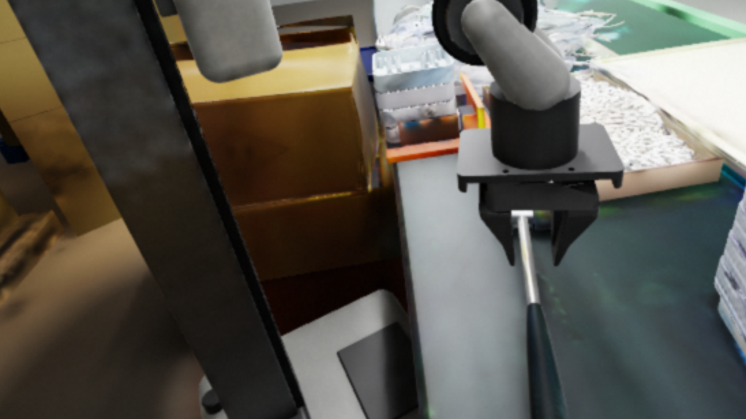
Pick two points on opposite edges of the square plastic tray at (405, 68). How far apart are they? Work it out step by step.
Actual size ≈ 11.1 cm
Opposite edges: (372, 73), (452, 61)
Apparent size = √((452 − 372)² + (73 − 61)²) = 81 px
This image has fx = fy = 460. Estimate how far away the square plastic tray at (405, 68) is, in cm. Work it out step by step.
Distance = focal length × actual size / apparent size = 460 × 11.1 / 81 = 63.0 cm
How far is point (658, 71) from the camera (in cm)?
70.9
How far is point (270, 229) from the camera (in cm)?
110.6
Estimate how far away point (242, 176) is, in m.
1.040
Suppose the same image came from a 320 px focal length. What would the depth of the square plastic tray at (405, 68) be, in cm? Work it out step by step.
Distance = focal length × actual size / apparent size = 320 × 11.1 / 81 = 43.9 cm
